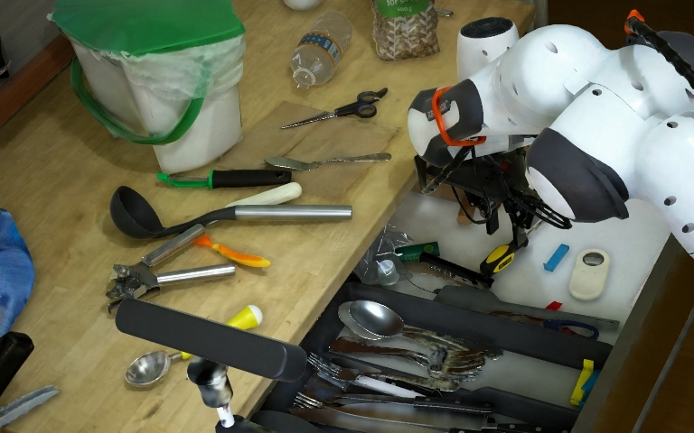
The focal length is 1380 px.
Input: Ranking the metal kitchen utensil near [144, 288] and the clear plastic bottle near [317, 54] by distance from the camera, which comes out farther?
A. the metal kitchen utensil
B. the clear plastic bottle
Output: B
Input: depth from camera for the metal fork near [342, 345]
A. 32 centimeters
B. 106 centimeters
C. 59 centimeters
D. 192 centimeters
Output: D
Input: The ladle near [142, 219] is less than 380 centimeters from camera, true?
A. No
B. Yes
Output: B
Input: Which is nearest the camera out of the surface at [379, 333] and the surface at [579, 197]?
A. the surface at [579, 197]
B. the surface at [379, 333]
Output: A
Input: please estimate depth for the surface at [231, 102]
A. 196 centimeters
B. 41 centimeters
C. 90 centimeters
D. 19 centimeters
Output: A
